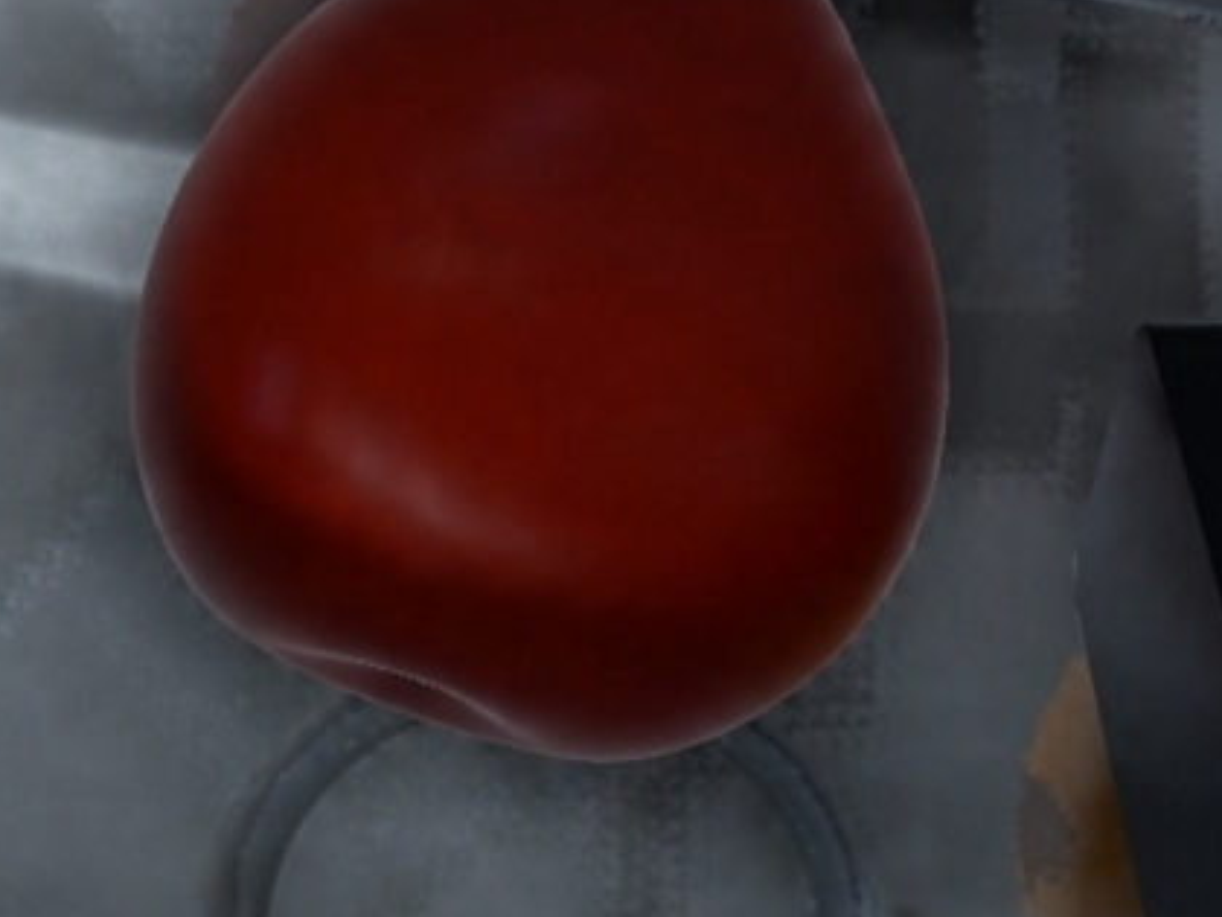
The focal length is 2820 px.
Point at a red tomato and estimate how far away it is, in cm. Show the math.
Position in the image: (443, 266)
Opposite edges: (160, 230), (948, 405)
Size in the image = sqrt((948 - 160)^2 + (405 - 230)^2) = 807 px
Actual size: about 4.0 cm
Distance from the camera = focal length * actual size / size in the image = 2820 * 4.0 / 807 = 14.0 cm
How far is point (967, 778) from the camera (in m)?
0.18
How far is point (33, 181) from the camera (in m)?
0.17
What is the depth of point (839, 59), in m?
0.15
